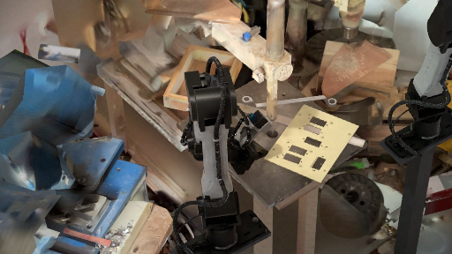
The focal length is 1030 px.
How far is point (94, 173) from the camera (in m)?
2.20
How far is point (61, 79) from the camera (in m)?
2.11
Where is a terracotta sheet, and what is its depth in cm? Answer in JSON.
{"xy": [357, 60], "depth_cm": 283.7}
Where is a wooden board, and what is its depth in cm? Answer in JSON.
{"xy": [379, 74], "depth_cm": 280.3}
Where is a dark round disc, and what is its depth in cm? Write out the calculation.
Position in the image: (343, 200)
Endpoints: (347, 238), (353, 172)
Apparent size = sqrt((353 - 347)^2 + (238 - 172)^2) = 66 px
Physical size: about 19.0 cm
Depth = focal length * physical size / apparent size = 1030 * 19.0 / 66 = 296.5 cm
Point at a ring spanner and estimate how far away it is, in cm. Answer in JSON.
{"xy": [304, 100], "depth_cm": 258.3}
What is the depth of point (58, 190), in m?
2.18
